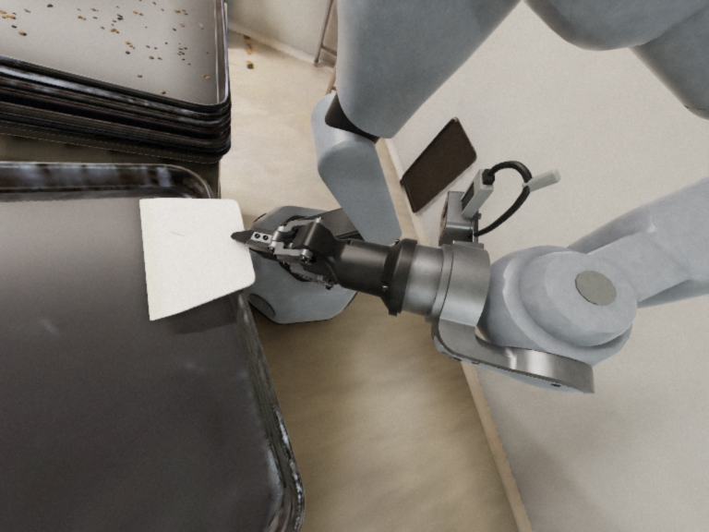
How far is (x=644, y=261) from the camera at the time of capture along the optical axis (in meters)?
0.150

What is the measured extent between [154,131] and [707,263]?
54.2 cm

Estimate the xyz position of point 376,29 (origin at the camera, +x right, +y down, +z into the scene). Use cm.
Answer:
(2.7, -29.1, 28.1)

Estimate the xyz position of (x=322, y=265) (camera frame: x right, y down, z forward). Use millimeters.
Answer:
(-30, 0, 217)

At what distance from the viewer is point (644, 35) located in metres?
0.177

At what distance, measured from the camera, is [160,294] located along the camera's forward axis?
0.710ft

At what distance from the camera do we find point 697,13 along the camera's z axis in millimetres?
162

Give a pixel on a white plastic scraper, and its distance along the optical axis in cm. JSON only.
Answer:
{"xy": [181, 238], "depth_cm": 24.0}

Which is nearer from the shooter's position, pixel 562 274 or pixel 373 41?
pixel 562 274

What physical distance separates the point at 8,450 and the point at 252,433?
158 mm

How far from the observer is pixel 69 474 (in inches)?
6.49

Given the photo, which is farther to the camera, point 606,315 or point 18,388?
point 18,388

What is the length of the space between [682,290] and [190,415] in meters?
0.392

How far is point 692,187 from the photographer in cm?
16.9

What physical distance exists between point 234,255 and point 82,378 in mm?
152

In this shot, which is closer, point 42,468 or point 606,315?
point 606,315

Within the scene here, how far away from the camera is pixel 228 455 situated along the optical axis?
0.672 feet

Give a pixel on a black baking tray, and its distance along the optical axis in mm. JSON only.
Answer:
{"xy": [111, 96], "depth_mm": 260}

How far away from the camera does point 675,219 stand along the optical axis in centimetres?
15.6
